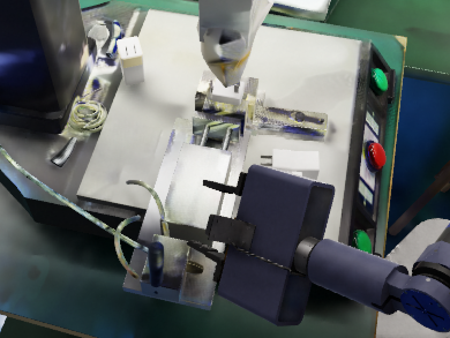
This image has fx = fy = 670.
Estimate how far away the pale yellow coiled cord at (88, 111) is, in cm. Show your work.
Physical span: about 5.6 cm
Opposite edges: (70, 115), (106, 108)
Span in pixels = sqrt((106 - 70)^2 + (115 - 108)^2) = 37 px
Distance from the camera = focal length * physical span / span in pixels = 670 * 5.6 / 37 = 101.4 cm
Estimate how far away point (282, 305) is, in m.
0.667
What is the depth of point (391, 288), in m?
0.590
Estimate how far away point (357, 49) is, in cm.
107.7
